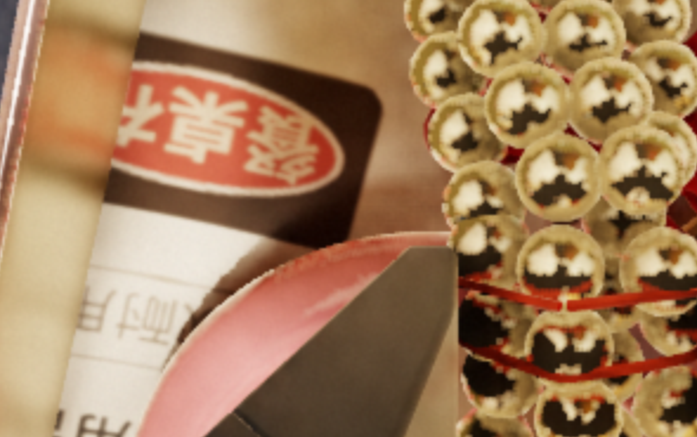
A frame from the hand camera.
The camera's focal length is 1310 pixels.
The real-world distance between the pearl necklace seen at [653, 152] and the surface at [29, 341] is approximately 0.070 m.
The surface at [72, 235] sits 0.143 m from the camera.
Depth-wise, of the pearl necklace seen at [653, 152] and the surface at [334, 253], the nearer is the pearl necklace seen at [653, 152].
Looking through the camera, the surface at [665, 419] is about 0.107 m away.
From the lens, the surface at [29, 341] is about 0.136 m away.
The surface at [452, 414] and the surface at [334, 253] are 0.051 m apart.
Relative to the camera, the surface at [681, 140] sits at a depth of 0.104 m.
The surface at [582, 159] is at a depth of 0.100 m.
